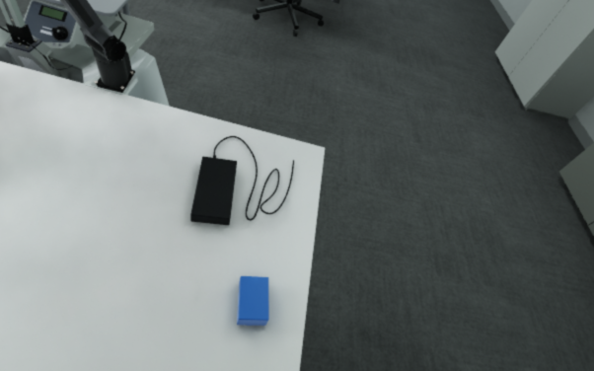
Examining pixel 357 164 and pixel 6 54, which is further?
pixel 357 164

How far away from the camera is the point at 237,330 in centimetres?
70.7

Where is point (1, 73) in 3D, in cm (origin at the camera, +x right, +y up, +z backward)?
(-82.1, 31.1, -98.8)

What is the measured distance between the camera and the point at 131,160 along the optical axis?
90.5 cm

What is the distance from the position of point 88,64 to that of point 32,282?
2.676 feet

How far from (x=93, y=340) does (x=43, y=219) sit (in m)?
0.294

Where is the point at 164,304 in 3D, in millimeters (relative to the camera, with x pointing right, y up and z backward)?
(-263, -236, -706)

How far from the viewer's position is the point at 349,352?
1470mm

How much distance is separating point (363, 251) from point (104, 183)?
1.285 m

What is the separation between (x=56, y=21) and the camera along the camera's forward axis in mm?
1162

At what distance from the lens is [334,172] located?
6.878 feet

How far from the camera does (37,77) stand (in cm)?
101.0

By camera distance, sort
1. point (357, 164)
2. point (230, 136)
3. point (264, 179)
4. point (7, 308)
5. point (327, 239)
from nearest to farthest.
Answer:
point (7, 308), point (264, 179), point (230, 136), point (327, 239), point (357, 164)

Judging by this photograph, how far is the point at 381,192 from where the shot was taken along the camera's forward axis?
6.817ft

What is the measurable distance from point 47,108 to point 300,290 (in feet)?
2.687

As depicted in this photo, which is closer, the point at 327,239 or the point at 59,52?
the point at 59,52

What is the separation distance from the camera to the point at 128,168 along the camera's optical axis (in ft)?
2.912
